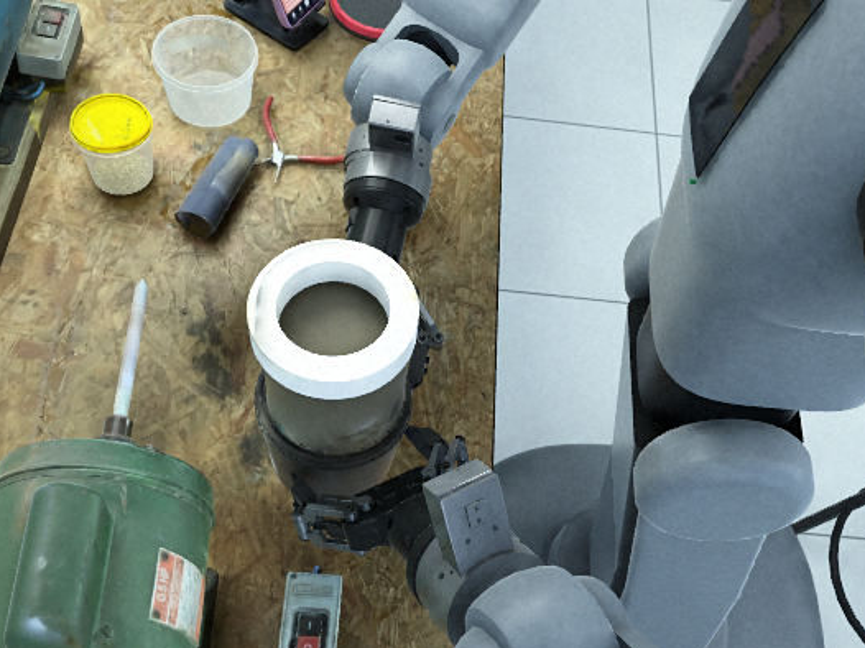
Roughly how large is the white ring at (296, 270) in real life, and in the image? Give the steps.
Real size ≈ 11.3 cm
Opposite edges: (247, 319), (417, 319)
Apparent size = 417 − 247 = 170 px
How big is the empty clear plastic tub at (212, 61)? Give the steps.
Real size ≈ 11.8 cm
Opposite edges: (204, 15), (204, 126)
Apparent size = 126 − 15 = 111 px
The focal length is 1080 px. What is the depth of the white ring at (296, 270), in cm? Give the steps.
Distance from the camera = focal length × real size ÷ apparent size = 1080 × 11.3 ÷ 170 = 71.8 cm
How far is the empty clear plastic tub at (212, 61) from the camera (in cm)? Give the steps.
Distance from the camera = focal length × real size ÷ apparent size = 1080 × 11.8 ÷ 111 = 114.8 cm
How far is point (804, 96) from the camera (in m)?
0.570
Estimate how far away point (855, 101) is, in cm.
53.6
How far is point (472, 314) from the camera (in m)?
1.080
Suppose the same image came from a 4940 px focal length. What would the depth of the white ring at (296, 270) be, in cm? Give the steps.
Distance from the camera = focal length × real size ÷ apparent size = 4940 × 11.3 ÷ 170 = 328.4 cm
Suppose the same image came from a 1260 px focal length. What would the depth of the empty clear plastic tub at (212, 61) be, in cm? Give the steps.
Distance from the camera = focal length × real size ÷ apparent size = 1260 × 11.8 ÷ 111 = 133.9 cm
